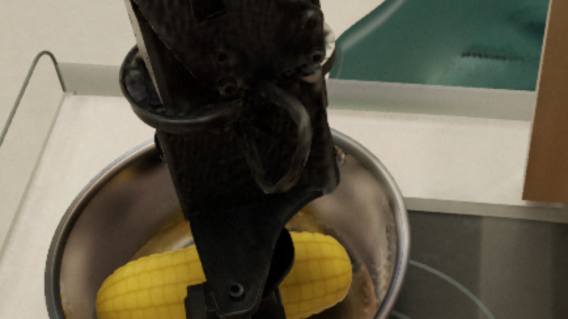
Input: Give me the range from the camera to the point at 408,52.
Output: 105.5cm.
Input: Give me the range from the camera to the point at 268,15.
Output: 24.7cm.
Input: Give me the range from the camera to the point at 122,188.
Output: 36.7cm.
Input: Give me the range from the camera to the point at 445,216.
Output: 39.6cm.
Input: Give me the range from the camera to the point at 139,141.
Output: 44.0cm.
